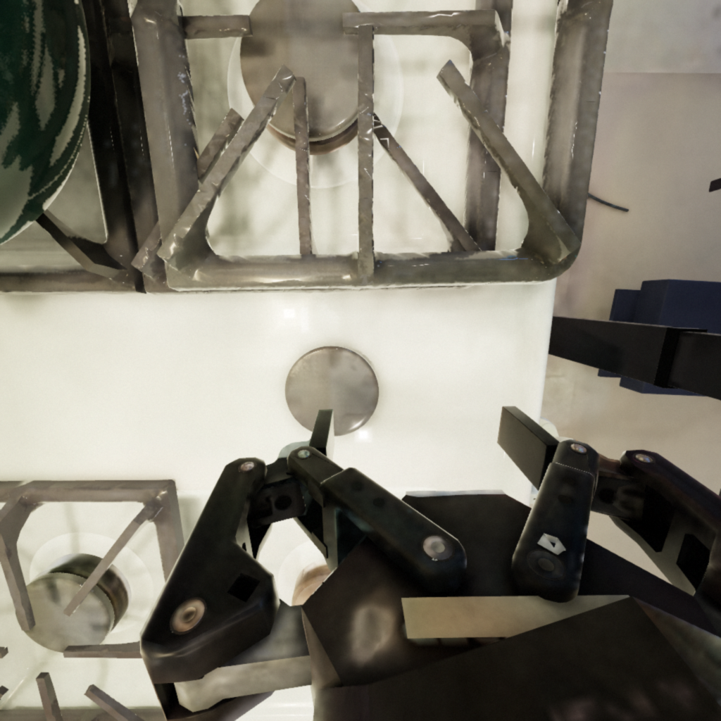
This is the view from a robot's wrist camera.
(1) how far is the stove grate at pixel (x=162, y=34) off the gripper centerline, left or right? Use cm.
Solution: left: 12.3 cm
(2) State the lateral offset of the grate at pixel (x=12, y=524) with respect to the gripper tips. Use cm.
Solution: left: 27.9 cm
(3) side-to-side offset of the burner cap at pixel (x=309, y=389) from fingertips
Use cm.
Solution: left: 6.3 cm
(4) Is the spot at pixel (x=343, y=357) left or right of the gripper, and by how much? Use cm.
Solution: left: 3.9 cm
(5) Please give the horizontal and the vertical move that line up the jaws with the spot at pixel (x=60, y=488). Use cm.
Solution: left: 25.2 cm and down: 8.1 cm
